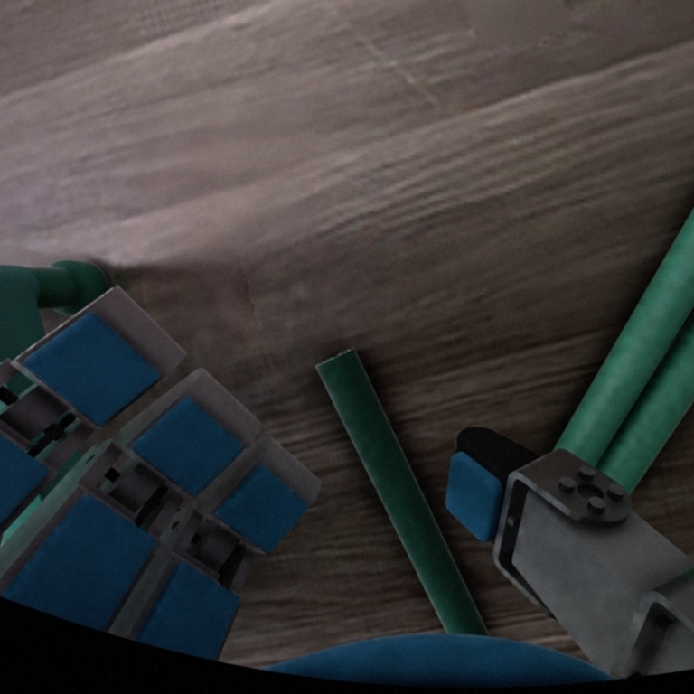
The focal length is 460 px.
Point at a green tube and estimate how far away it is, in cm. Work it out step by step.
Position in the image: (345, 398)
Edge pixels: (385, 508), (421, 491)
Size in pixels = √((421 − 385)² + (508 − 491)²) = 40 px
True size ≈ 2.0 cm
Distance from the camera = focal length × true size / size in pixels = 460 × 2.0 / 40 = 23.0 cm
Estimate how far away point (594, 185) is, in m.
0.215
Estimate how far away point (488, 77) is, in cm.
21.5
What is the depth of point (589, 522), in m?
0.105
